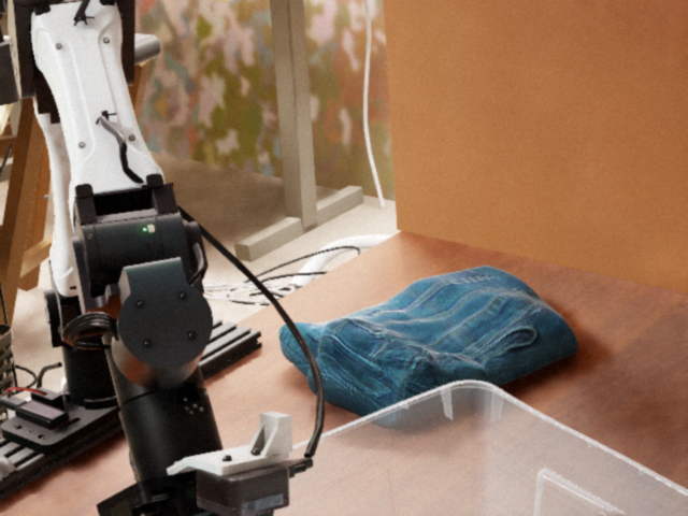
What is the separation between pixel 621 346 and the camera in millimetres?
1441

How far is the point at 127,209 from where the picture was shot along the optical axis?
0.95m

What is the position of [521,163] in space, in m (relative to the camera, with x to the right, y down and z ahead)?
(0.206, -0.109, 1.623)

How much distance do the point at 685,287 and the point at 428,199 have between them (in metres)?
0.34

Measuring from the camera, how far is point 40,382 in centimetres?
136.0

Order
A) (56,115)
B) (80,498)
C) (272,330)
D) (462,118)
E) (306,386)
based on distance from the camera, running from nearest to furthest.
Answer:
(56,115) → (80,498) → (306,386) → (272,330) → (462,118)

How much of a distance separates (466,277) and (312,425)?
0.27 meters

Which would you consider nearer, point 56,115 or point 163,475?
point 163,475

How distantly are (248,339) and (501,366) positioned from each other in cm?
27.8

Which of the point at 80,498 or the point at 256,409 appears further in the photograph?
the point at 256,409

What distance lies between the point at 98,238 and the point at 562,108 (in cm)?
78.3

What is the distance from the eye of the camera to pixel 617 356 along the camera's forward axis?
1.42m

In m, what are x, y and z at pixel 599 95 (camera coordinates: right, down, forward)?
(0.279, -0.178, 1.529)

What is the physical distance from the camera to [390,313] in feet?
4.64

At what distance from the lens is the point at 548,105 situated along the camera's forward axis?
157.3cm

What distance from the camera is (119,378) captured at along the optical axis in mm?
898

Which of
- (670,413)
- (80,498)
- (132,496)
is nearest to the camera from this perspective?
(132,496)

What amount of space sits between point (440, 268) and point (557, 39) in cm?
30.4

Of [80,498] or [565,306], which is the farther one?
[565,306]

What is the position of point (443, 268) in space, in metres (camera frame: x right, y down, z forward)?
(0.117, 0.012, 1.654)

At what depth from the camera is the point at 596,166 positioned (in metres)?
1.56

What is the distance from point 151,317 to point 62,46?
27.1 cm

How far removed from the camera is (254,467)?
826 millimetres
